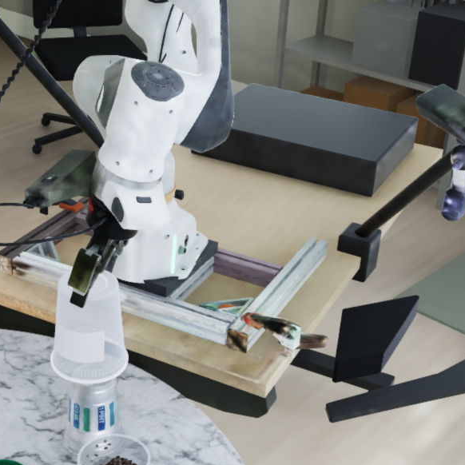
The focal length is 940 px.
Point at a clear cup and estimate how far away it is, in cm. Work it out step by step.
Position in the image: (96, 342)
Opposite edges: (55, 326), (122, 326)
Size in the image = 122 - 55 = 67 px
Actual size ≈ 9.6 cm
Depth = focal length · actual size / size in the image = 940 · 9.6 / 67 = 134.7 cm
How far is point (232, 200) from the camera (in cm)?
215.0
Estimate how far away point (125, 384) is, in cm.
160.2
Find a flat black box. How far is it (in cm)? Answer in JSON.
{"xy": [293, 129], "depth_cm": 231.4}
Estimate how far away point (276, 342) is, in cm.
164.6
